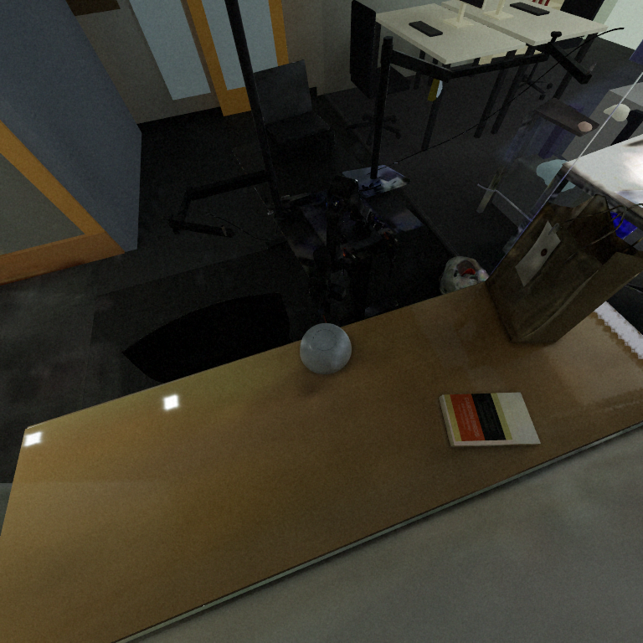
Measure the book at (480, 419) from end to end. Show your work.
True span ≈ 22.0 cm
Edge pixels: (443, 420), (530, 418)
Span in pixels = √((530 − 443)² + (420 − 418)²) = 87 px
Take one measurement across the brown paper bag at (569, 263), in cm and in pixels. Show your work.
True span ≈ 27.2 cm
Edge pixels: (533, 220), (602, 303)
Span in pixels = √((602 − 533)² + (303 − 220)²) = 108 px
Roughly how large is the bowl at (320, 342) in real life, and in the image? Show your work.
True span ≈ 16.0 cm
Edge pixels: (299, 348), (351, 348)
Span in pixels = 351 − 299 = 52 px
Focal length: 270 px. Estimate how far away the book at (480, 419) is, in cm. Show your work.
Distance = focal length × true span / span in pixels = 270 × 22.0 / 87 = 68.3 cm
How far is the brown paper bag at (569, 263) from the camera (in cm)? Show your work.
Distance = focal length × true span / span in pixels = 270 × 27.2 / 108 = 68.0 cm
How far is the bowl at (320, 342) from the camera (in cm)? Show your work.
Distance = focal length × true span / span in pixels = 270 × 16.0 / 52 = 83.1 cm
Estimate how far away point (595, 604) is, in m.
0.219
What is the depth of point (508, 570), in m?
0.311
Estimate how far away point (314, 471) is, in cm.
69.2
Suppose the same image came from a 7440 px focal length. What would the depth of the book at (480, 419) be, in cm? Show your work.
Distance = focal length × true span / span in pixels = 7440 × 22.0 / 87 = 1881.4 cm
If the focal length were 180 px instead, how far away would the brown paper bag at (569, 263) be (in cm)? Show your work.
Distance = focal length × true span / span in pixels = 180 × 27.2 / 108 = 45.3 cm
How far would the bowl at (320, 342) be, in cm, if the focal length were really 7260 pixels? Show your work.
Distance = focal length × true span / span in pixels = 7260 × 16.0 / 52 = 2233.8 cm
